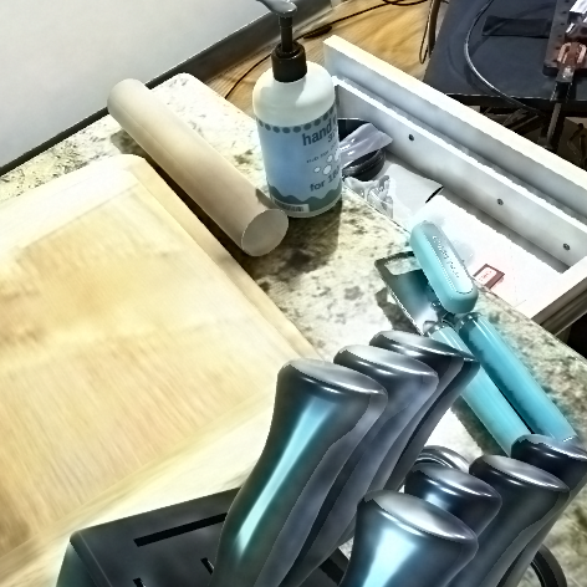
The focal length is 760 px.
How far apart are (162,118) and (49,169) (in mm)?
147

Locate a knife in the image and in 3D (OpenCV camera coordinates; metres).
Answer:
(325,406), at (0.008, 0.028, 0.189)

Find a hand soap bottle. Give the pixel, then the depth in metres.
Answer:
[292, 137], 0.626 metres

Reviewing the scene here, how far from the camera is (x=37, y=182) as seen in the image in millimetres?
788

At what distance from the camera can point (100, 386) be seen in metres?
0.56

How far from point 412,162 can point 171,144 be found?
31.5cm

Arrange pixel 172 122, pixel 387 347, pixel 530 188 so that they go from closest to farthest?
pixel 387 347 → pixel 172 122 → pixel 530 188

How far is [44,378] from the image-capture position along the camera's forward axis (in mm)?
573

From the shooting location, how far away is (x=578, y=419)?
1.752 ft

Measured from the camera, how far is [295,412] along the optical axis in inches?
7.70

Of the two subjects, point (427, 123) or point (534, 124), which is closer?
point (427, 123)

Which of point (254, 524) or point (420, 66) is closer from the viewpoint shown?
point (254, 524)

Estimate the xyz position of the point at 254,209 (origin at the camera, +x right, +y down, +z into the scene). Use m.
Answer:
(-0.033, -0.070, 0.643)

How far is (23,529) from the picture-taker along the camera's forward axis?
19.32 inches

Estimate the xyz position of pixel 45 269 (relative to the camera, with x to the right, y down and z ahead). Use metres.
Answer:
(-0.217, -0.022, 0.653)

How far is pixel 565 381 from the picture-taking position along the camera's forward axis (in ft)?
1.82

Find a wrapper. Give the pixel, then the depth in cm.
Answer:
[366, 134], 90.9 cm

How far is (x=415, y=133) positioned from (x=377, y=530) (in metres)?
0.74

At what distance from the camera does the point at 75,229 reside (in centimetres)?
68.1

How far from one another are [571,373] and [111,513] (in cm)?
33.8
